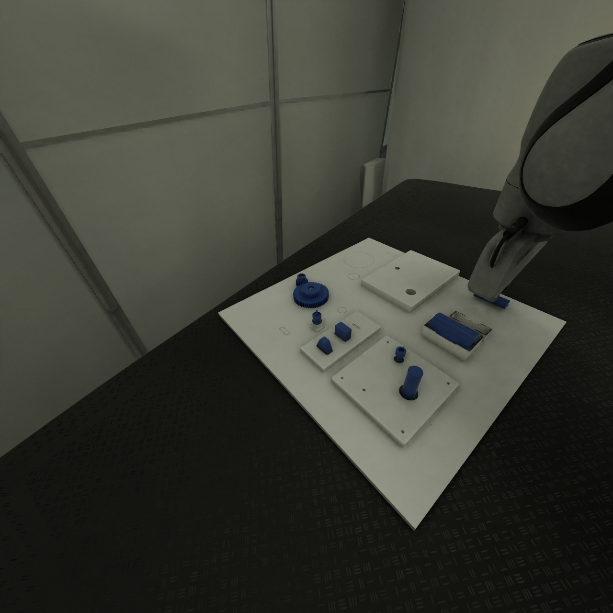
the blue peg at 411,376 vs the large blue cylinder at 456,334 closest: blue peg
Distance (the surface at 438,426, the large blue cylinder at 456,334) (m): 0.13
the surface at 551,329 depth estimate (m): 0.41
the surface at 317,530 depth value (m): 0.25
the surface at 141,399 depth estimate (m): 0.36
depth at the surface at 256,279 (m): 0.55
